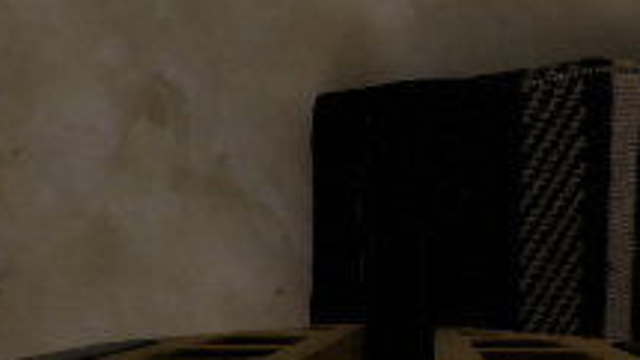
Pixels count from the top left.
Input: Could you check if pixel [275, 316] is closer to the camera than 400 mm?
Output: yes
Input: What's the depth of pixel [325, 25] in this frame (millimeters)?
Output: I'd estimate 163 mm.
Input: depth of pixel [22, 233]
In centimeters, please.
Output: Roughly 19.5 cm from the viewpoint.
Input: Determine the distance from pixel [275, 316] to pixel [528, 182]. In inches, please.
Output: Best guess: 3.8 in.
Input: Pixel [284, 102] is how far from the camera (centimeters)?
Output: Looks like 17.0 cm.
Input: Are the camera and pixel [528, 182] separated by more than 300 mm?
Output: no
